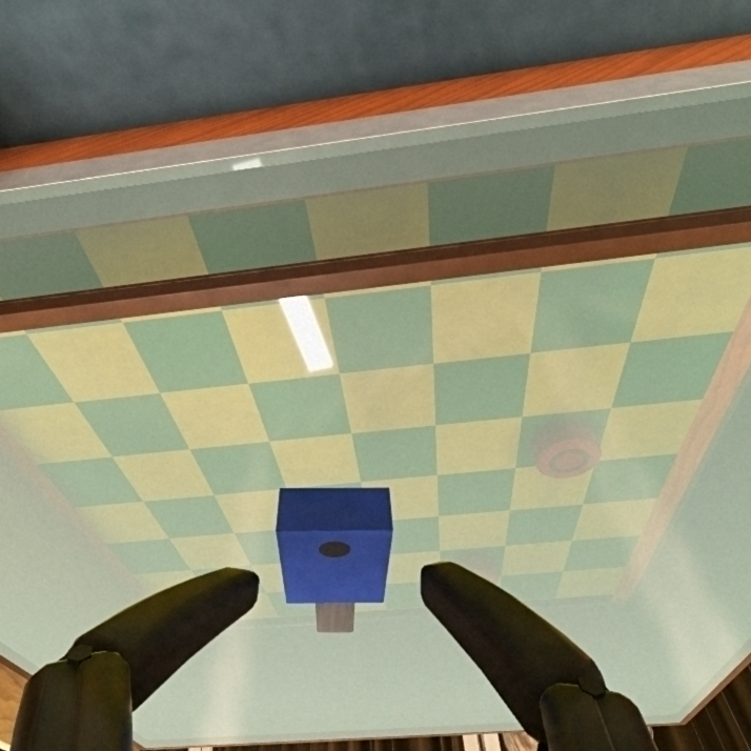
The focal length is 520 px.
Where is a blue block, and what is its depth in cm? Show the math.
Location: (354, 550)
Edge pixels: (279, 561), (388, 559)
Span in the image = sqrt((388 - 279)^2 + (561 - 559)^2) = 109 px
Real span ≈ 2.8 cm
Distance = focal length * real span / span in the image = 520 * 2.8 / 109 = 13.4 cm
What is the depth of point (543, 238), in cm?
8.9
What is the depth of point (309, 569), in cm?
13.6
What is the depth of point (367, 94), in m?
0.17
